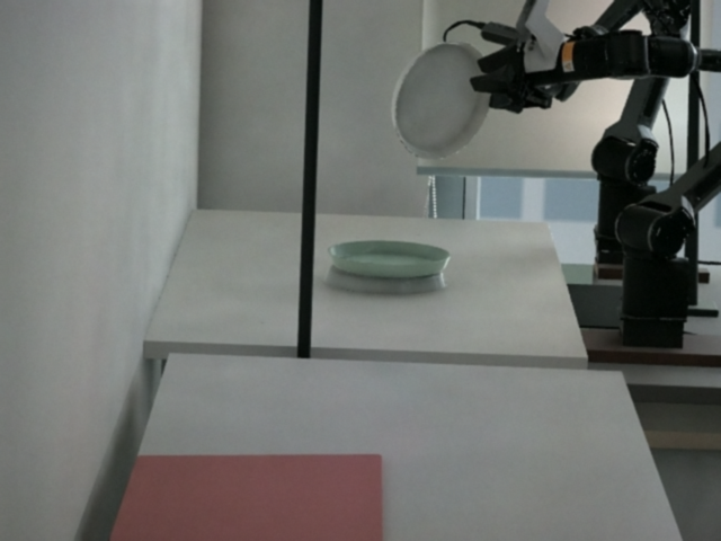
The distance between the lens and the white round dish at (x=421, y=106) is 4.32 m.
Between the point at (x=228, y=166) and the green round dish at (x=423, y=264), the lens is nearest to the green round dish at (x=423, y=264).
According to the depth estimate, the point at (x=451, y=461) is 3.36 m from the camera.
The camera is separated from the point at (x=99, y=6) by 3.12 m.
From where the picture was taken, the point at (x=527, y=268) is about 4.51 m away.
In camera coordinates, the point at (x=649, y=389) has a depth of 3.96 m.
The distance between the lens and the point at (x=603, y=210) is 4.68 m.
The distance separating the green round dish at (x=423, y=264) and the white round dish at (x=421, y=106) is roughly 0.24 m.
